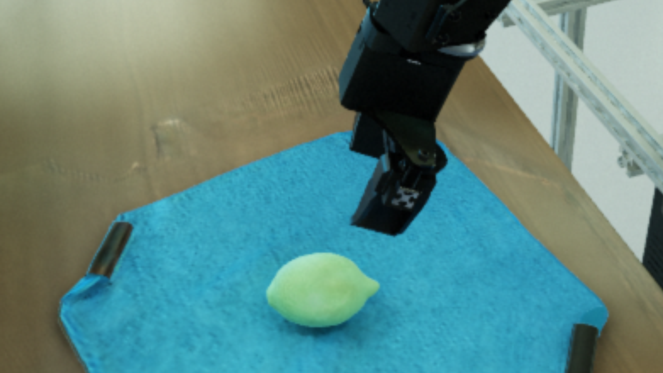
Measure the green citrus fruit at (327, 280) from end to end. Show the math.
True span ≈ 4.8 cm
Edge pixels: (294, 322), (347, 257)
Apparent span = √((347 − 294)² + (322 − 257)²) = 84 px
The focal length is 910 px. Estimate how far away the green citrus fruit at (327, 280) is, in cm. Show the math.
Distance = focal length × true span ÷ apparent span = 910 × 4.8 ÷ 84 = 52.0 cm
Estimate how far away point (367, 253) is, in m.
0.58
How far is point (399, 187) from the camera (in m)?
0.42
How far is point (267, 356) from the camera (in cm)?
53.5
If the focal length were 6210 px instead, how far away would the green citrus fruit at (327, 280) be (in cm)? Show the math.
Distance = focal length × true span ÷ apparent span = 6210 × 4.8 ÷ 84 = 354.9 cm
